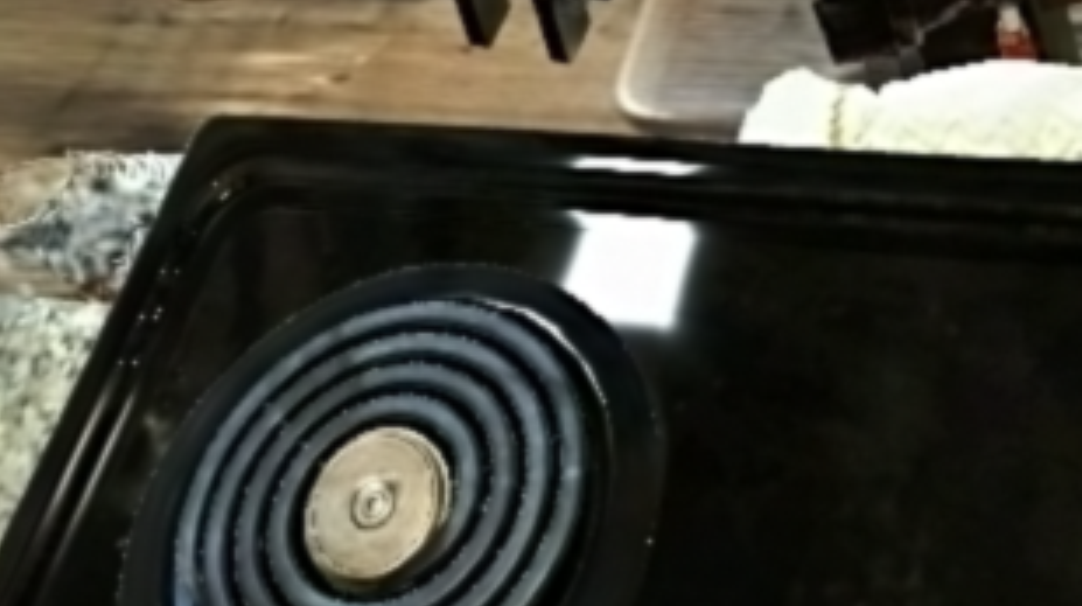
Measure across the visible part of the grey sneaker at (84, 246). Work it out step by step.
Physical span ≈ 9.2 cm
Opposite edges: (66, 283), (104, 207)
Span in pixels = sqrt((104 - 66)^2 + (283 - 207)^2) = 85 px
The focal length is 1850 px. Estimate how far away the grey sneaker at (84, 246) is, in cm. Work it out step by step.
Distance = focal length * physical span / span in pixels = 1850 * 9.2 / 85 = 200.2 cm
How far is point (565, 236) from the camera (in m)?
0.65
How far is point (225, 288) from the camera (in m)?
0.69
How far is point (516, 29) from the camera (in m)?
2.00
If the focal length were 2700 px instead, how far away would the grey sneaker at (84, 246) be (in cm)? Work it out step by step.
Distance = focal length * physical span / span in pixels = 2700 * 9.2 / 85 = 292.2 cm
